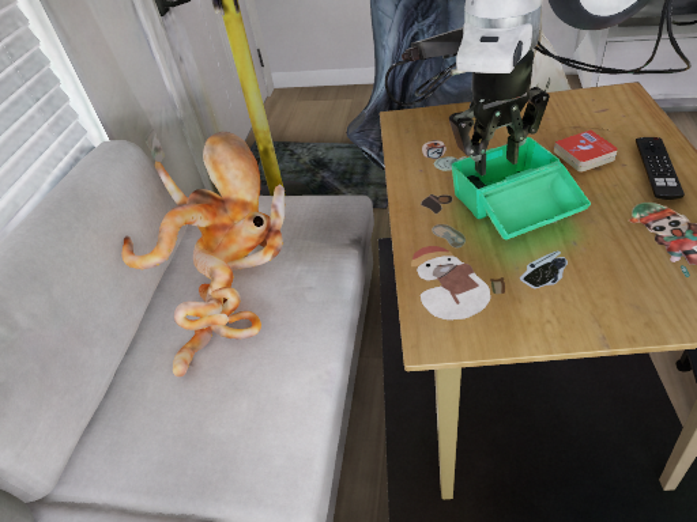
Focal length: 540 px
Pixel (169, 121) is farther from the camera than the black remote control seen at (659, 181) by 125.9 centimeters.
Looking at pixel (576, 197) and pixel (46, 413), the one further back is pixel (46, 413).
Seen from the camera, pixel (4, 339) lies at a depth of 104.6 centimeters.
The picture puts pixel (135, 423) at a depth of 123.9 centimeters.
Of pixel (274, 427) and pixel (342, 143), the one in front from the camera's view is pixel (274, 427).
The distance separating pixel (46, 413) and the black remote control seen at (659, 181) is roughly 122.1 centimeters.
